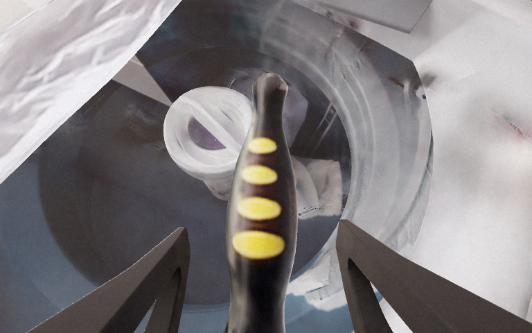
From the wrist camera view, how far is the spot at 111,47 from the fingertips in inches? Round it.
My estimate: 6 inches.

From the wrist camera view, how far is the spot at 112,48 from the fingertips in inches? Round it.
My estimate: 6 inches.

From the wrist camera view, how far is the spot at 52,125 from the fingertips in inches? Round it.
My estimate: 5 inches.

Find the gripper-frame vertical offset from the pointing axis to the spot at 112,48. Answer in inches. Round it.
Move 2 inches up.

